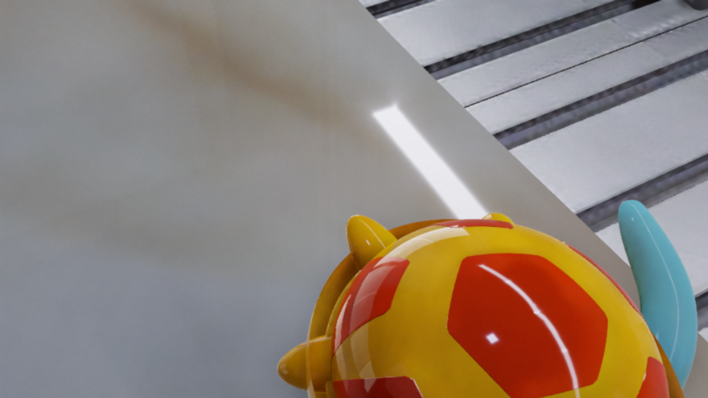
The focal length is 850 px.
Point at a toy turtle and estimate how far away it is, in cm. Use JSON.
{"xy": [575, 387], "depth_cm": 13.5}
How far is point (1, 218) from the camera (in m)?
0.234
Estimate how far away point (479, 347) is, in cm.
13.6
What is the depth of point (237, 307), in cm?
21.7
